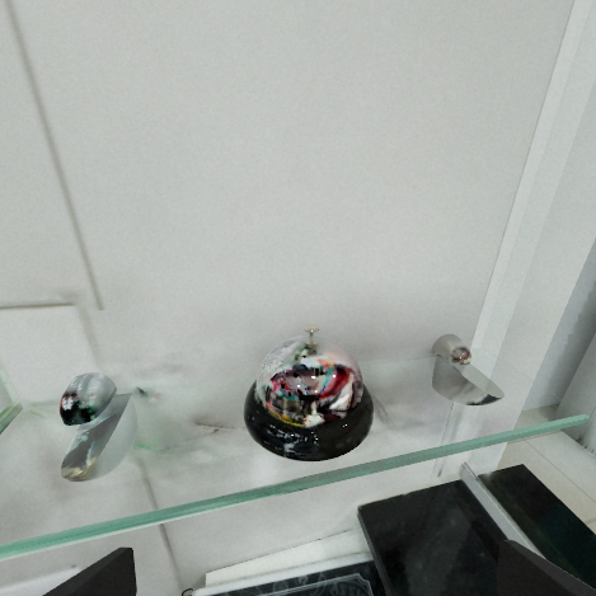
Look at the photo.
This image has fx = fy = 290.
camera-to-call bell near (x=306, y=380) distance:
6.1 inches
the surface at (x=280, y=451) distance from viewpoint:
5.9 inches
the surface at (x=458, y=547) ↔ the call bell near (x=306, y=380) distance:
12.2 inches
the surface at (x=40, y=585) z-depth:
9.3 inches
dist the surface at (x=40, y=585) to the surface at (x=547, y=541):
20.6 inches
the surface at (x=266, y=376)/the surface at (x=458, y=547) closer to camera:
the surface at (x=266, y=376)
